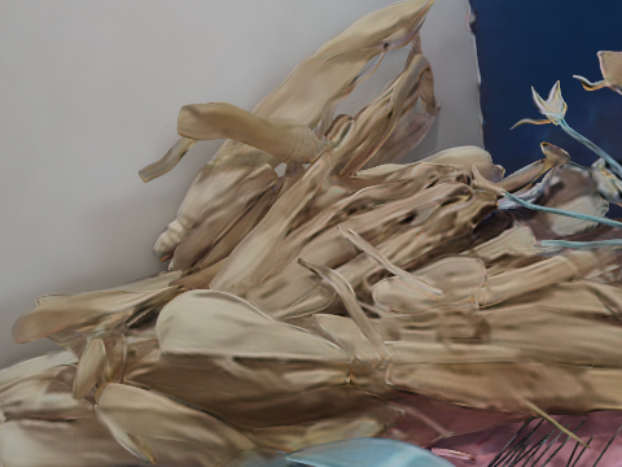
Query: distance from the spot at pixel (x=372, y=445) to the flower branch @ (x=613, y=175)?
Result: around 23.7 centimeters
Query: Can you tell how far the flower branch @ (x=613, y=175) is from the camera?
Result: around 26.8 centimeters
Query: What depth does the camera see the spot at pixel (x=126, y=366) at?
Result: around 23.3 centimeters
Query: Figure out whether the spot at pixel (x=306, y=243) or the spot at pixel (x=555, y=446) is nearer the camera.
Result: the spot at pixel (x=555, y=446)
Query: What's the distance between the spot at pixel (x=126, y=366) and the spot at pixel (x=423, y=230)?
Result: around 19.0 centimeters
